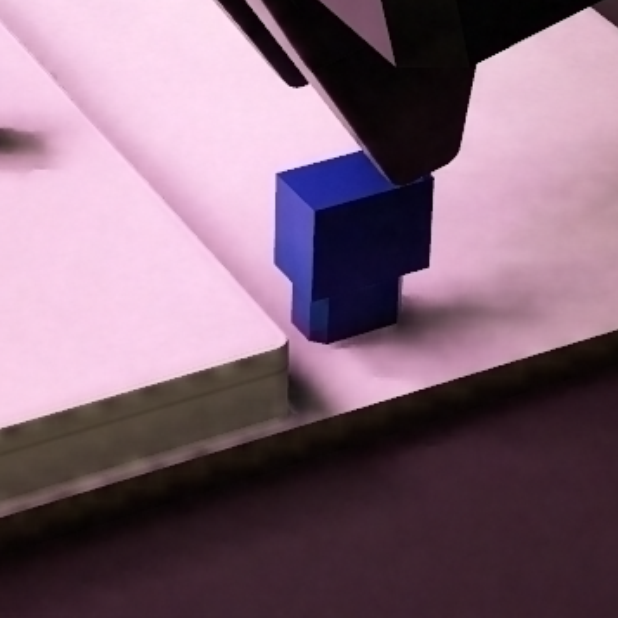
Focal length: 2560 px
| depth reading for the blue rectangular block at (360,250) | 0.385 m |
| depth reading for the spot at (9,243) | 0.391 m |
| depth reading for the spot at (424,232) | 0.390 m |
